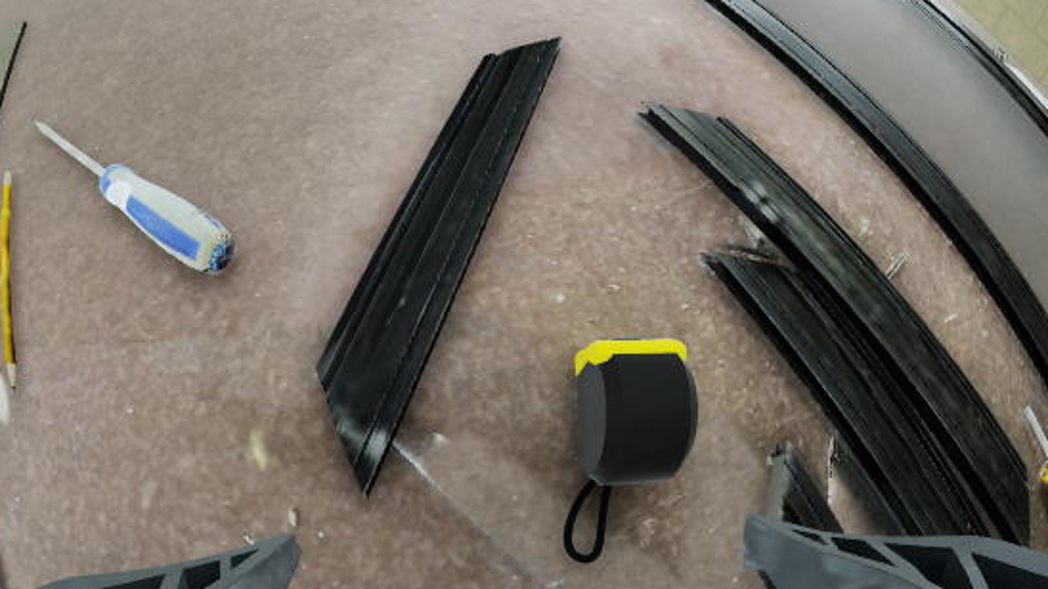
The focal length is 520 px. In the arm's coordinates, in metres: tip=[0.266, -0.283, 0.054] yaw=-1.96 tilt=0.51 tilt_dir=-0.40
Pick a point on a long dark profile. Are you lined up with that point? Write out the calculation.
Long dark profile: at (785, 203)
Spot straight below the gripper: (490, 547)
Error right in the picture: about 0.179 m
Error up in the picture: about 0.169 m
Picture right, in the arm's axes = (cos(yaw), sin(yaw)) = (cos(-1.96), sin(-1.96)) = (-0.379, -0.925)
Picture up, in the arm's axes = (-sin(yaw), cos(yaw)) = (0.925, -0.379)
Move = error right * picture right + error up * picture up = 0.179 * (-0.379, -0.925) + 0.169 * (0.925, -0.379) = (0.088, -0.230) m
New position = tip + move = (0.266, -0.283) + (0.088, -0.230) = (0.354, -0.513) m
Distance to move = sqrt(0.088^2 + (-0.230)^2) = 0.246 m
Lined up (within 0.02 m)? 0.246 >= 0.02, so no
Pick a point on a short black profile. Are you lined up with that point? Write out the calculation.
Short black profile: at (370, 406)
Spot straight below the gripper: (490, 547)
Error right in the picture: about -0.052 m
Error up in the picture: about 0.060 m
Picture right, in the arm's axes = (cos(yaw), sin(yaw)) = (cos(-1.96), sin(-1.96)) = (-0.379, -0.925)
Picture up, in the arm's axes = (-sin(yaw), cos(yaw)) = (0.925, -0.379)
Move = error right * picture right + error up * picture up = -0.052 * (-0.379, -0.925) + 0.060 * (0.925, -0.379) = (0.075, 0.025) m
New position = tip + move = (0.266, -0.283) + (0.075, 0.025) = (0.341, -0.258) m
Distance to move = sqrt(0.075^2 + 0.025^2) = 0.079 m
Lined up (within 0.02 m)? 0.079 >= 0.02, so no
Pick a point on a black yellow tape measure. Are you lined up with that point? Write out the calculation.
Black yellow tape measure: at (643, 414)
Spot straight below the gripper: (490, 547)
Error right in the picture: about 0.051 m
Error up in the picture: about 0.046 m
Picture right, in the arm's axes = (cos(yaw), sin(yaw)) = (cos(-1.96), sin(-1.96)) = (-0.379, -0.925)
Picture up, in the arm's axes = (-sin(yaw), cos(yaw)) = (0.925, -0.379)
Move = error right * picture right + error up * picture up = 0.051 * (-0.379, -0.925) + 0.046 * (0.925, -0.379) = (0.023, -0.065) m
New position = tip + move = (0.266, -0.283) + (0.023, -0.065) = (0.289, -0.348) m
Distance to move = sqrt(0.023^2 + (-0.065)^2) = 0.069 m
Lined up (within 0.02 m)? 0.069 >= 0.02, so no
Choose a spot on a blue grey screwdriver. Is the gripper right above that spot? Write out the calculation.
Blue grey screwdriver: at (155, 209)
Spot straight below the gripper: (490, 547)
Error right in the picture: about -0.179 m
Error up in the picture: about 0.150 m
Picture right, in the arm's axes = (cos(yaw), sin(yaw)) = (cos(-1.96), sin(-1.96)) = (-0.379, -0.925)
Picture up, in the arm's axes = (-sin(yaw), cos(yaw)) = (0.925, -0.379)
Move = error right * picture right + error up * picture up = -0.179 * (-0.379, -0.925) + 0.150 * (0.925, -0.379) = (0.207, 0.109) m
New position = tip + move = (0.266, -0.283) + (0.207, 0.109) = (0.473, -0.174) m
Distance to move = sqrt(0.207^2 + 0.109^2) = 0.234 m
Lined up (within 0.02 m)? 0.234 >= 0.02, so no
